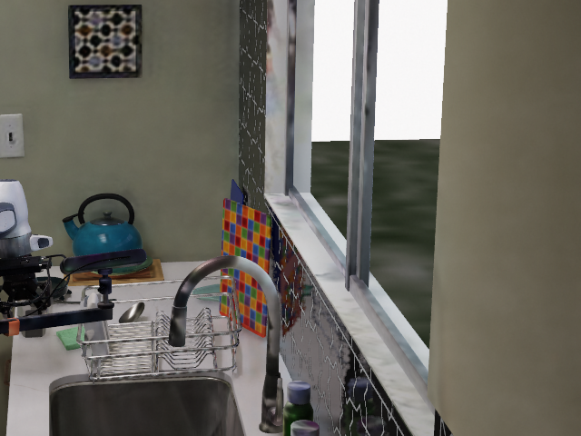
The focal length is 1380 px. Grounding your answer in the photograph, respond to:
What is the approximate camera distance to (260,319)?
3471mm

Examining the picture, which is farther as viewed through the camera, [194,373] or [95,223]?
[95,223]

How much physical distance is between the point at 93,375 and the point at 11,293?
0.27m

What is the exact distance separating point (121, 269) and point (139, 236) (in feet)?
0.35

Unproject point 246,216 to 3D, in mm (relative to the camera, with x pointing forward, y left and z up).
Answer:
(3488, 111, 3)

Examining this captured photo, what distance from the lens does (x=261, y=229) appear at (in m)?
3.43

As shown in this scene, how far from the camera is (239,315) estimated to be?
3.25 m

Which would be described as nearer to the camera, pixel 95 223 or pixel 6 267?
pixel 6 267

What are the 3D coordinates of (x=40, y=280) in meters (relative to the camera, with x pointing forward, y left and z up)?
(3.801, 0.689, -0.171)

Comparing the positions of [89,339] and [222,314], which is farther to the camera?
[222,314]

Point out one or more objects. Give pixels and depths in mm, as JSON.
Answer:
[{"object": "blue kettle", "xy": [107, 230], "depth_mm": 3871}, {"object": "faucet", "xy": [179, 328], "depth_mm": 2828}]

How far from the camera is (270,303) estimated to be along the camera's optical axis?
2.87 metres

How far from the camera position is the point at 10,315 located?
3208 millimetres

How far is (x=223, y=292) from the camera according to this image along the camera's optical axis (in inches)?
142.40

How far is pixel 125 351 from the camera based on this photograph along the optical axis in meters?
3.33

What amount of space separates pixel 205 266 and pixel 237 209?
71.9 centimetres

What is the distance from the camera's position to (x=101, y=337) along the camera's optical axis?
10.710ft
